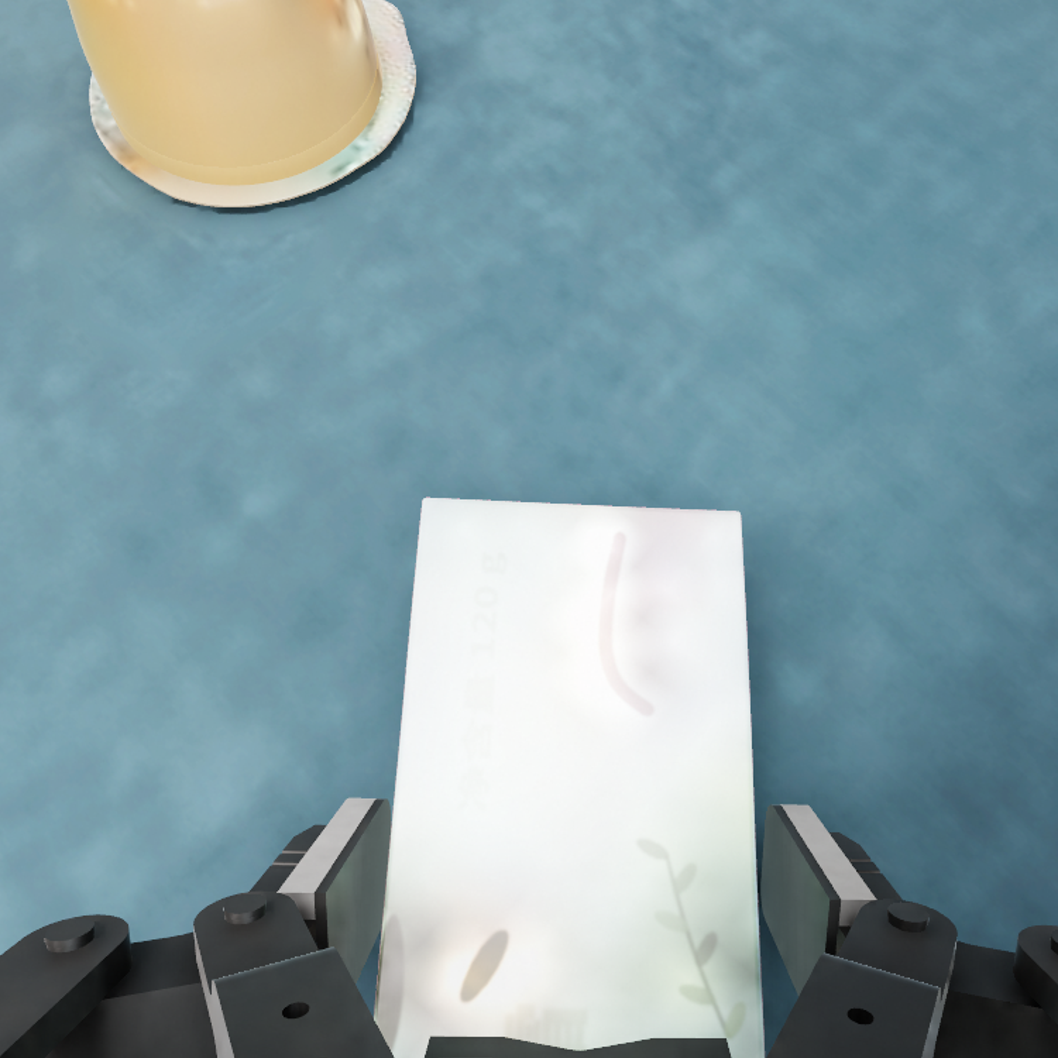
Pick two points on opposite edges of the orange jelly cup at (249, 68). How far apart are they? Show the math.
Actual size ≈ 8.4 cm
Endpoints: (90, 68), (414, 68)
Apparent size = 414 - 90 = 324 px
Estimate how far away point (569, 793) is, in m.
0.132
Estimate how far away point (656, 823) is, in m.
0.132
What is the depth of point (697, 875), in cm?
12.9
